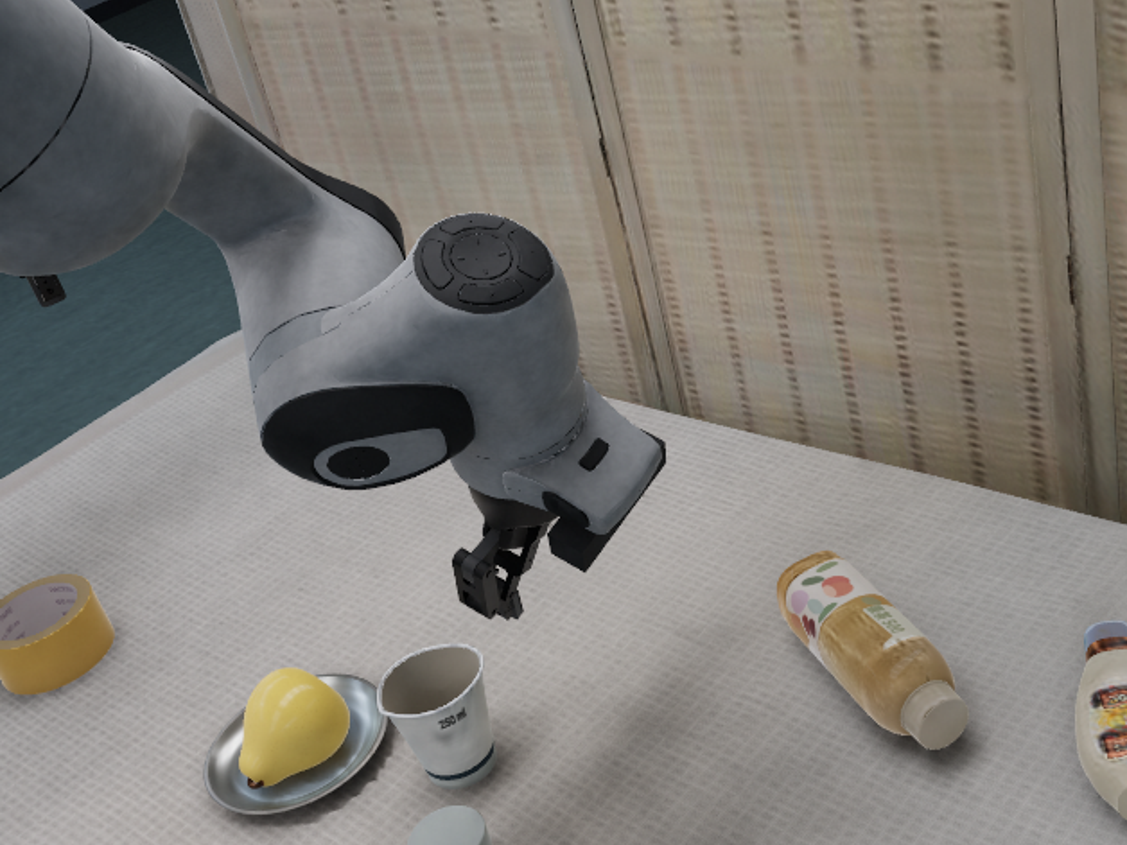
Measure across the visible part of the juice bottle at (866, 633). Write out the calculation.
Physical span: about 6.6 cm
Edge pixels: (829, 671), (894, 606)
Span in the image = sqrt((894 - 829)^2 + (671 - 606)^2) = 92 px
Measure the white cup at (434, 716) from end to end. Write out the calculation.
Physical span: about 9.9 cm
Edge pixels: (426, 647), (444, 787)
Span in the image = sqrt((444 - 426)^2 + (787 - 647)^2) = 141 px
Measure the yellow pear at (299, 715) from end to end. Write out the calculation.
Physical span: about 7.7 cm
Edge pixels: (242, 744), (340, 695)
Span in the image = sqrt((340 - 242)^2 + (744 - 695)^2) = 110 px
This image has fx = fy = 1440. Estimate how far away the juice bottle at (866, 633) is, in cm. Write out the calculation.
Distance = focal length * physical span / span in the image = 1440 * 6.6 / 92 = 103.3 cm
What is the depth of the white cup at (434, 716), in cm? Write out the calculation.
Distance = focal length * physical span / span in the image = 1440 * 9.9 / 141 = 101.1 cm
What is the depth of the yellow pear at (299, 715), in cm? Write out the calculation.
Distance = focal length * physical span / span in the image = 1440 * 7.7 / 110 = 100.8 cm
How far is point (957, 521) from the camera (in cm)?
117.4
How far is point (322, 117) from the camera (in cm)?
162.1
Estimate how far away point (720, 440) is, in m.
1.34
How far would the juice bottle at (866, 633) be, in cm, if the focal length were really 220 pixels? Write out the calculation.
Distance = focal length * physical span / span in the image = 220 * 6.6 / 92 = 15.8 cm
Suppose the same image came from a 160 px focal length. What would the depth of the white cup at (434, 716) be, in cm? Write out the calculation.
Distance = focal length * physical span / span in the image = 160 * 9.9 / 141 = 11.2 cm
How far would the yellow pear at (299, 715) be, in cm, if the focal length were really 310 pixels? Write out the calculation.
Distance = focal length * physical span / span in the image = 310 * 7.7 / 110 = 21.7 cm
